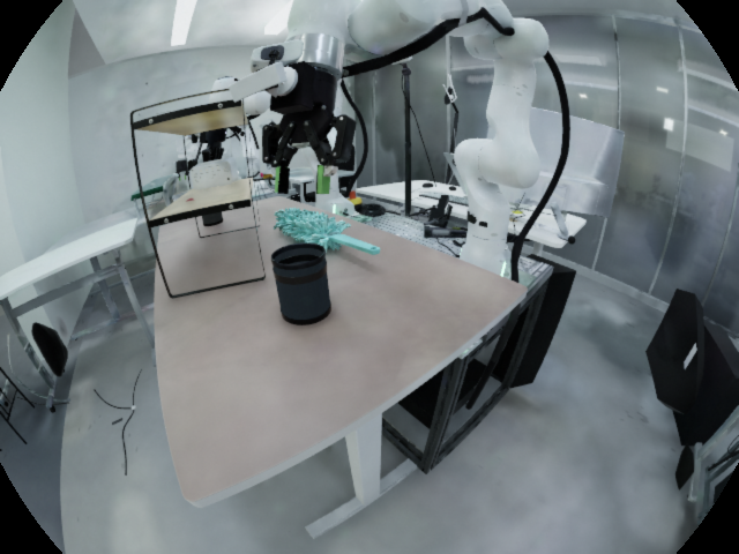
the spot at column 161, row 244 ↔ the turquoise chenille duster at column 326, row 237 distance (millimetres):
620
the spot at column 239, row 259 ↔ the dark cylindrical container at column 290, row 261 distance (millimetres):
273
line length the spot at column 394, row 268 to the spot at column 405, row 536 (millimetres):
916
